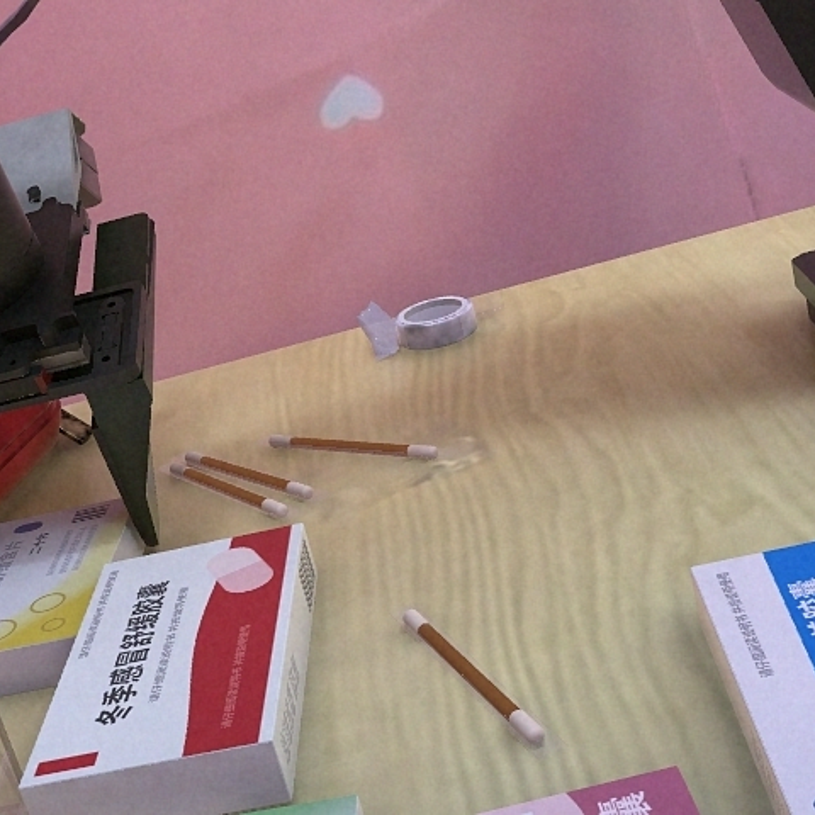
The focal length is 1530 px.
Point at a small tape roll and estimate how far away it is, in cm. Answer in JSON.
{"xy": [433, 314], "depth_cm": 71.0}
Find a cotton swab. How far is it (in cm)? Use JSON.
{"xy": [428, 455], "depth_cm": 57.7}
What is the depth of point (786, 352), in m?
0.587
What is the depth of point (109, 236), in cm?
58.0
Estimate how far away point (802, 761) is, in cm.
33.5
